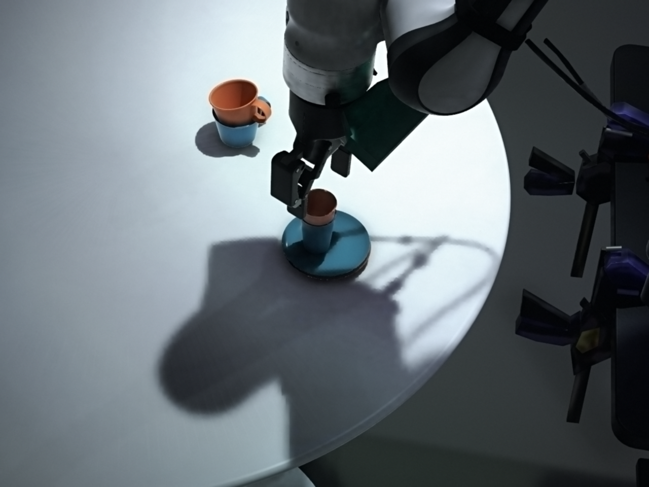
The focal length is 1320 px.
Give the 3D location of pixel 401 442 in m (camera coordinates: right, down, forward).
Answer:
(0.151, 0.387, 2.573)

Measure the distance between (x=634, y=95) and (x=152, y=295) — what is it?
67.5 centimetres

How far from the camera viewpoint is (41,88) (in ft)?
5.383

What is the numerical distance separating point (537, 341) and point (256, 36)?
0.537m

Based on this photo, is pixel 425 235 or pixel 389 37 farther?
pixel 425 235

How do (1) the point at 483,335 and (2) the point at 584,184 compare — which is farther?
(1) the point at 483,335

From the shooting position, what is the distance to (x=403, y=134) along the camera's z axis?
125.0cm

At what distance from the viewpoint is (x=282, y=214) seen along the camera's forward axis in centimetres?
152.0

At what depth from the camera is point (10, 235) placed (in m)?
1.487

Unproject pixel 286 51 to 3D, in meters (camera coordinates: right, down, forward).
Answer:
(-0.036, -0.180, 1.242)

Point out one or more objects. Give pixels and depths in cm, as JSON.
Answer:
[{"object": "orange mug", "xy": [239, 94], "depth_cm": 158.2}, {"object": "blue cup", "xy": [316, 237], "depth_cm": 144.7}, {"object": "blue mug", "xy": [243, 138], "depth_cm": 157.0}]

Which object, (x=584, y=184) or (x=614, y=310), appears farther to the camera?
(x=584, y=184)

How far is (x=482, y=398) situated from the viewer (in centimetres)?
264.3

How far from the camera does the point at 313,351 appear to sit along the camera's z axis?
4.584 ft

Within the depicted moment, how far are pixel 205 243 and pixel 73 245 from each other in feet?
0.485

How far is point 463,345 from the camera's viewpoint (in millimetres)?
2727

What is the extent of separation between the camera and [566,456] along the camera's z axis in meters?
2.563

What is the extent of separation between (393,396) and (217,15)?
62.9 cm
